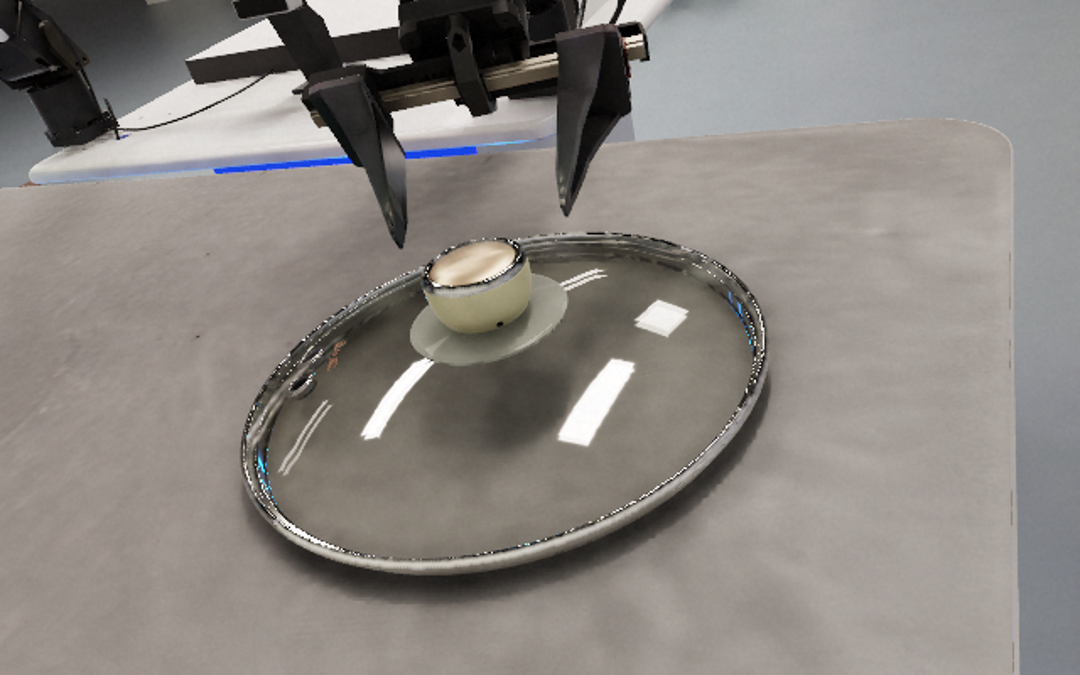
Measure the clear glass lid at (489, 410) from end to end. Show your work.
Real size ≈ 22.4 cm
Endpoints: (268, 521), (744, 283)
Size in pixels = sqrt((744 - 268)^2 + (521 - 283)^2) = 532 px
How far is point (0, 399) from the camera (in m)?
0.476
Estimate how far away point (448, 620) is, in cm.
27.1
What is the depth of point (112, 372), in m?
0.472
